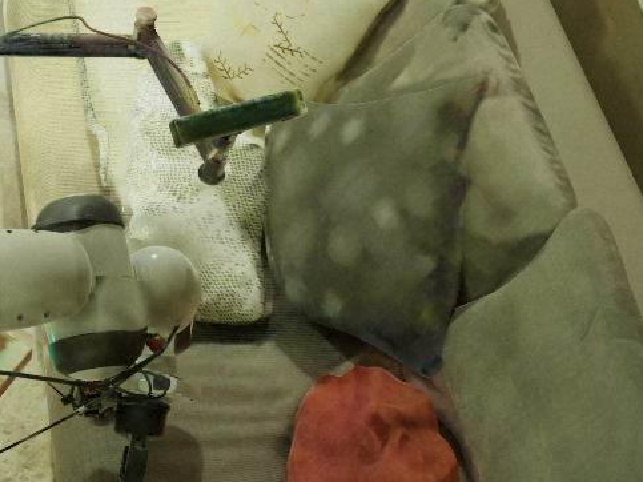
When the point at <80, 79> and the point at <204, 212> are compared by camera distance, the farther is the point at <80, 79>.
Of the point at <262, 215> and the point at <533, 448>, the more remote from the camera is the point at <262, 215>.
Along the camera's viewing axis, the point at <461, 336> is two hundred eight centimetres out.
